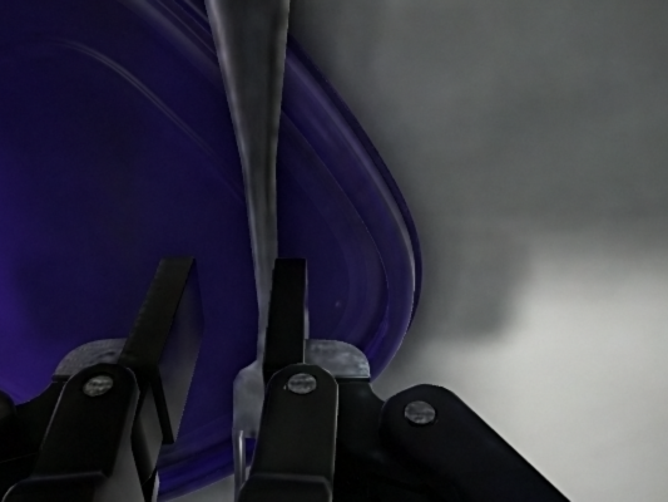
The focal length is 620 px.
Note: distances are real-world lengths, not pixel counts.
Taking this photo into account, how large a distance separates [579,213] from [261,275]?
0.086 m

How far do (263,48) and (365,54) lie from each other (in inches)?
1.09

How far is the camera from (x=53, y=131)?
15.0 centimetres

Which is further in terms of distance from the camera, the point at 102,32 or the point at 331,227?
the point at 331,227

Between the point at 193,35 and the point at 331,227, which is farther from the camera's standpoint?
the point at 331,227

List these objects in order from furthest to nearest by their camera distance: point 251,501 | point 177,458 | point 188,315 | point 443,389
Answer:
point 177,458, point 188,315, point 443,389, point 251,501

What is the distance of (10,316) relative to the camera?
17.9 centimetres

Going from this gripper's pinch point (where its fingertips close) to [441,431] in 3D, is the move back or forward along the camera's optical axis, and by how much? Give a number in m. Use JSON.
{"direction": "back", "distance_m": 0.052}

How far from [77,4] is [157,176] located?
0.140 feet

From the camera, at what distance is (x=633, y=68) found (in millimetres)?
146

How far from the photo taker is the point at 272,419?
3.67 inches

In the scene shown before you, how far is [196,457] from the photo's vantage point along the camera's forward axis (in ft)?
0.694

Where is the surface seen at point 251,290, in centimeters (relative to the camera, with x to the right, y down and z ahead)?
(-2.3, 1.1, 17.5)

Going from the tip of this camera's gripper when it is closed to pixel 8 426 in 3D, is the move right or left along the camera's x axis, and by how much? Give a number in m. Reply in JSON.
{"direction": "left", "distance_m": 0.028}

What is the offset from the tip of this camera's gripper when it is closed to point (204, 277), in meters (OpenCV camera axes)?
(-0.014, -0.002, 0.029)

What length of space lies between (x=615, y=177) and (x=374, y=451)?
0.105 metres

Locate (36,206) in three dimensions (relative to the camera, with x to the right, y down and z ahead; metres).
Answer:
(-0.077, -0.012, 0.160)

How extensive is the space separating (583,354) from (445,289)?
0.051 metres

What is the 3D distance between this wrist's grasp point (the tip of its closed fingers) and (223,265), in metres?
0.028

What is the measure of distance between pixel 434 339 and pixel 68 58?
0.408 ft

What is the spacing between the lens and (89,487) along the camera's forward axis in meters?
0.078

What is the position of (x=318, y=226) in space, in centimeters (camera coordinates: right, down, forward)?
(-0.4, -0.7, 16.5)

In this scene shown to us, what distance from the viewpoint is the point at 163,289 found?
126 mm

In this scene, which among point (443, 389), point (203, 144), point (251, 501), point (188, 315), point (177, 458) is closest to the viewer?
point (251, 501)

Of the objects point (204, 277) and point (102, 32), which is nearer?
point (102, 32)

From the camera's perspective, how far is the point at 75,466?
8.5 centimetres

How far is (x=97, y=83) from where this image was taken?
144 millimetres
